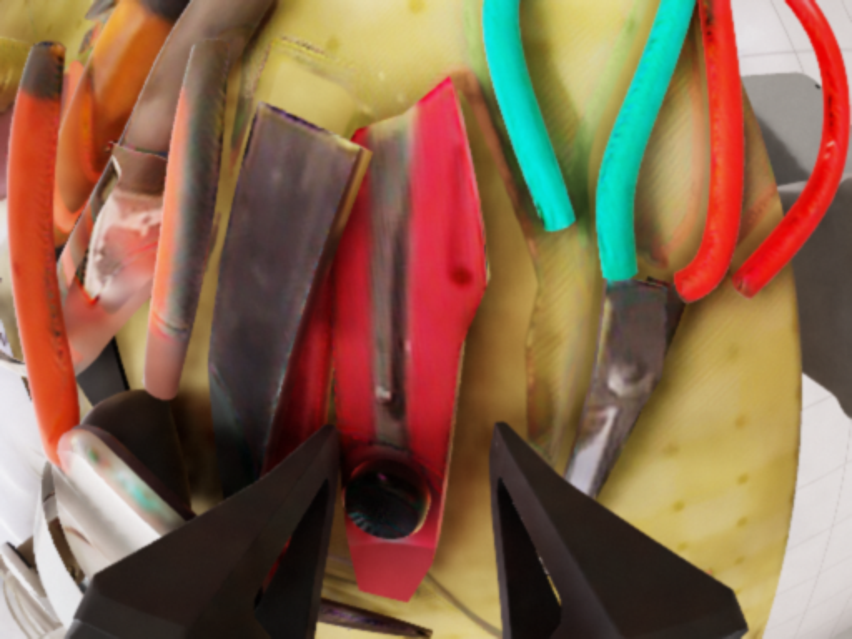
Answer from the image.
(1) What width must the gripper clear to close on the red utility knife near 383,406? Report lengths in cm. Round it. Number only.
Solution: 3
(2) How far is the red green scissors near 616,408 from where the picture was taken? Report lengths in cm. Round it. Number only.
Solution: 10
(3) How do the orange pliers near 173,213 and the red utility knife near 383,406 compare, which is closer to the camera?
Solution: orange pliers
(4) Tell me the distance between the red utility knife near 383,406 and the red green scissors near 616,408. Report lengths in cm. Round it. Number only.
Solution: 6
